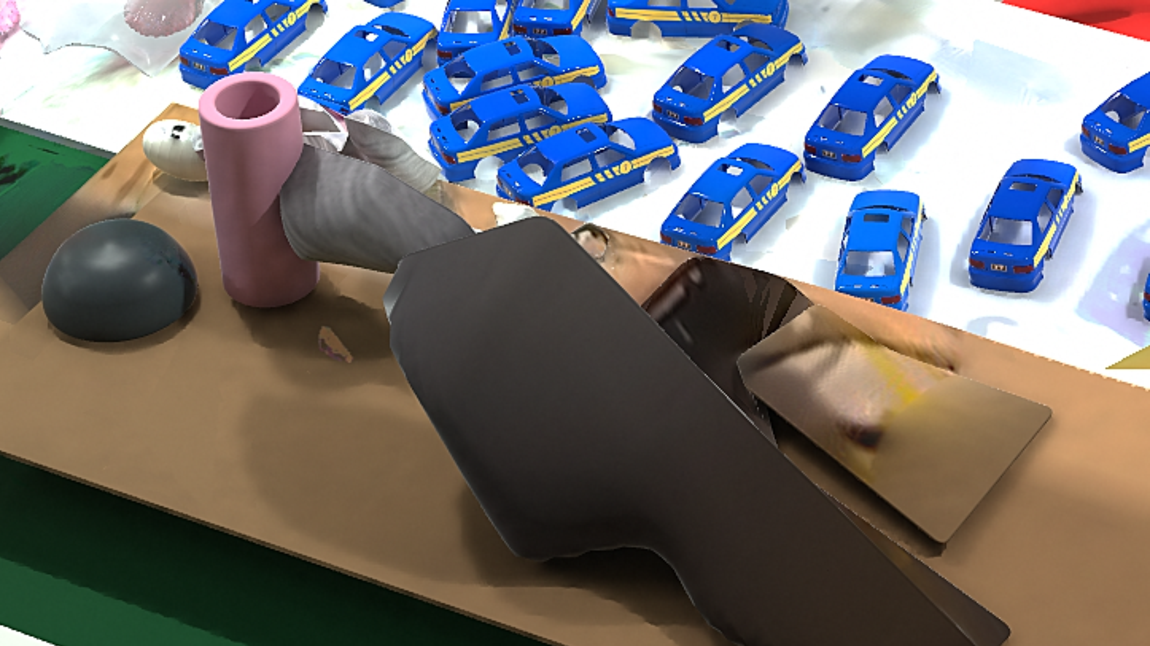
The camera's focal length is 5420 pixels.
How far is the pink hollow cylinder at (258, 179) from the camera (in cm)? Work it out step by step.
Actual size ~ 16.3 cm
Edge pixels: (243, 73), (276, 306)
Size in pixels = sqrt((276 - 243)**2 + (306 - 73)**2) = 235 px
Depth = focal length * actual size / size in pixels = 5420 * 16.3 / 235 = 375.9 cm
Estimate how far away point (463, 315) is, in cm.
343.1
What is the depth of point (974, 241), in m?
3.680
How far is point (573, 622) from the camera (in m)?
3.380
